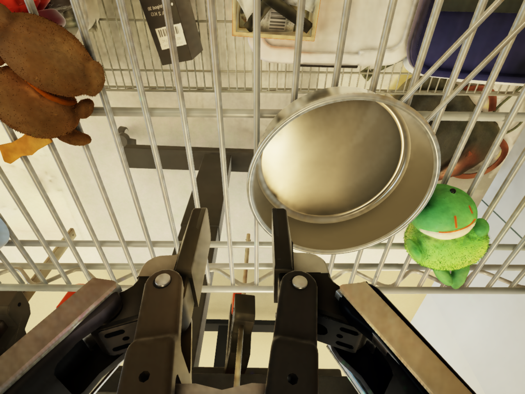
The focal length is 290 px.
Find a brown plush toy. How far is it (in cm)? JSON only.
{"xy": [34, 85], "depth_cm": 12.2}
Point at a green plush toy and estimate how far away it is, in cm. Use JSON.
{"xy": [455, 245], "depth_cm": 17.2}
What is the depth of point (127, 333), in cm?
9.0
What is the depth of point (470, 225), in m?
0.165
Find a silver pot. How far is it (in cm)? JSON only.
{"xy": [355, 147], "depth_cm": 16.4}
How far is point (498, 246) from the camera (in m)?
0.222
